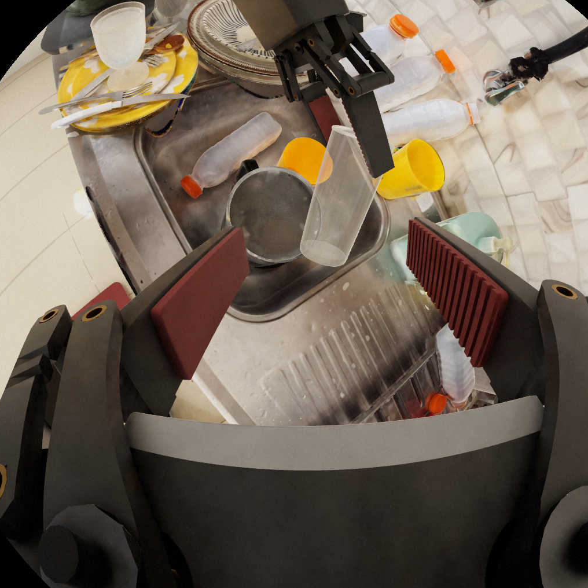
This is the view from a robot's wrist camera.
### What do the fingertips have to move, sideways, up/down and forward/back, to reach the yellow cup at 414,176, in millimeters?
136 mm to the right, 21 mm up, 287 mm forward

### What do the fingertips have to move, sideways, up/down and forward/back, to reach the clear glass at 345,189, in millimeters?
18 mm to the right, 12 mm up, 114 mm forward

### What do the fingertips have to move, sideways, up/down and forward/back, to reach the goblet at 131,70, in millimeters?
276 mm to the left, 220 mm up, 232 mm forward

### What do the fingertips have to move, sideways, up/down and forward/back, to reach the surface at 406,22, in millimeters?
118 mm to the right, 272 mm up, 271 mm forward

### What do the fingertips have to move, sideways, up/down and forward/back, to reach the surface at 267,66, in millimeters?
86 mm to the left, 203 mm up, 320 mm forward

